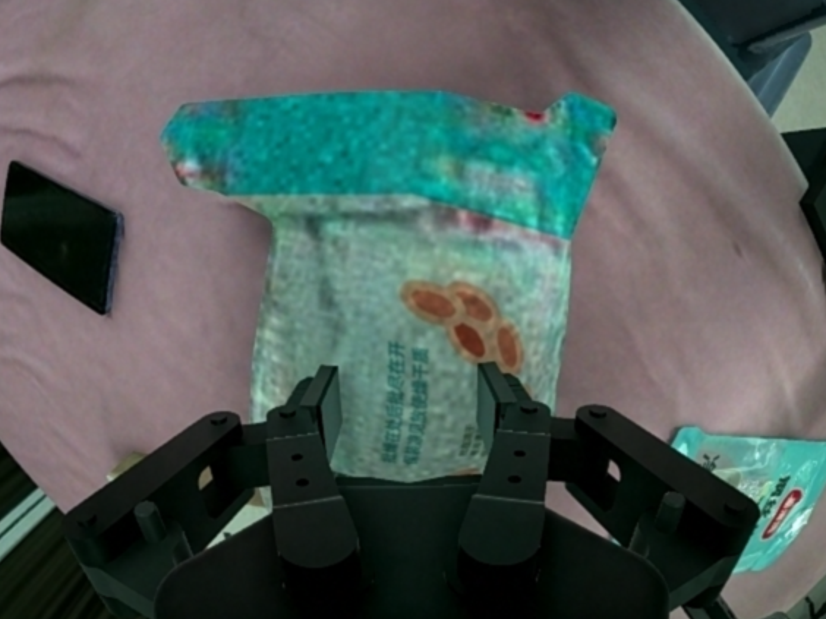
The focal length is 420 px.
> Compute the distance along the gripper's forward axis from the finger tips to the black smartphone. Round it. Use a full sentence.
The remaining forward travel before the fingers are even with the black smartphone is 4 inches.
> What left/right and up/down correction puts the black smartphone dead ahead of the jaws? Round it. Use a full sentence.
To center the black smartphone on the tool axis, the gripper moves 11 inches left and 2 inches up.
